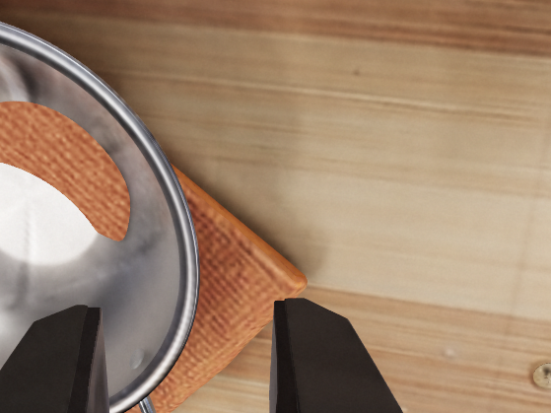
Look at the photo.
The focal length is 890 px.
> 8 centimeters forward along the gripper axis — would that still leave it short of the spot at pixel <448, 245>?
no
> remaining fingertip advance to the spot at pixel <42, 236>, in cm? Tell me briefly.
6.1 centimeters from the fingertips.
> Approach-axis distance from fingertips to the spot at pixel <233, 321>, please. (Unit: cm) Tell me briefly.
4.5 centimeters or so.
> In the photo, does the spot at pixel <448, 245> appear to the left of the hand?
no
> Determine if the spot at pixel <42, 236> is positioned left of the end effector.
yes
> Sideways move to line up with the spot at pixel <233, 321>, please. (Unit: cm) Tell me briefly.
That's 0.9 centimeters to the right.
